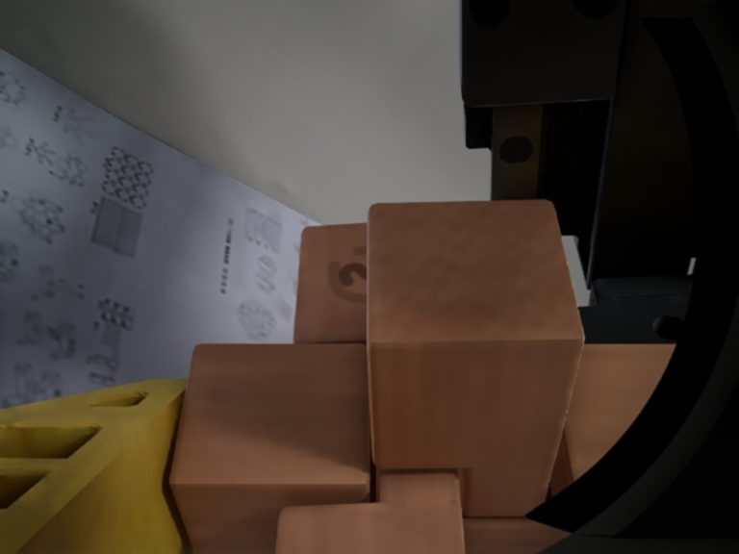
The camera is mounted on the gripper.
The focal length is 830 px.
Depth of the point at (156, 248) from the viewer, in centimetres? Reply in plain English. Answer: 31.0 cm.
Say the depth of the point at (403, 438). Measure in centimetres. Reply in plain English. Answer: The point at (403, 438) sits about 8.0 cm away.
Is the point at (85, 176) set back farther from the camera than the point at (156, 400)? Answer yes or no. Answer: Yes
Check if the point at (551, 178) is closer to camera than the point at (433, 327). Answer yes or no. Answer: No
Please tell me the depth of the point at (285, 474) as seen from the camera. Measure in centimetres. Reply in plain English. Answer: Looks like 8.5 cm.
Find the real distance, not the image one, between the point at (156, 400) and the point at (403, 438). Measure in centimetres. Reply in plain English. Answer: I get 2.8 cm.
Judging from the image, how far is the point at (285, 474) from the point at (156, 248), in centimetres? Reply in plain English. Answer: 23.8 cm
